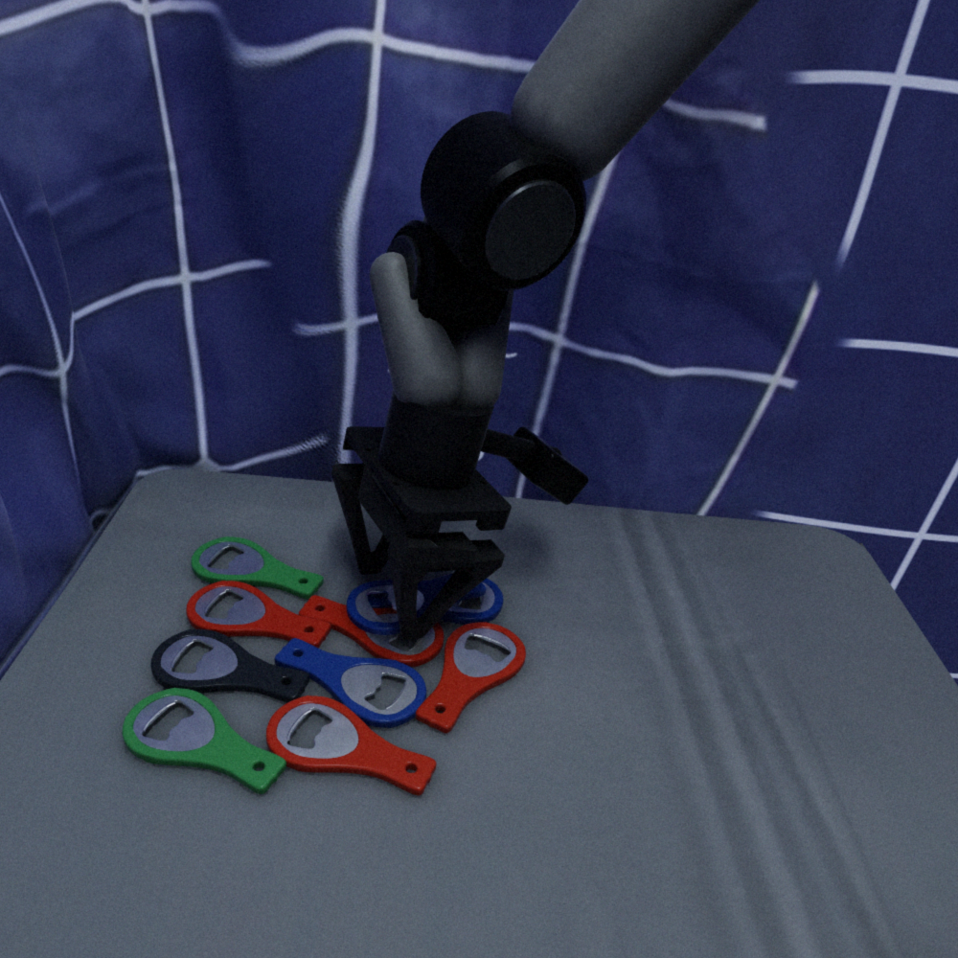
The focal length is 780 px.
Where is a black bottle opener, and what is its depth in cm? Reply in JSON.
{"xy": [232, 675], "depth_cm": 45.5}
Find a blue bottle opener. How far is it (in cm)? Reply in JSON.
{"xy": [367, 617], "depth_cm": 49.4}
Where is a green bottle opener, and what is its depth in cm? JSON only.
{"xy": [273, 570], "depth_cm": 53.6}
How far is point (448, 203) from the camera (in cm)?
36.0
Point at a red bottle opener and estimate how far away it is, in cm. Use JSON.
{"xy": [353, 737], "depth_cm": 42.5}
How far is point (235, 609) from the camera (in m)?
0.502
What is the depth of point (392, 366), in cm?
41.6
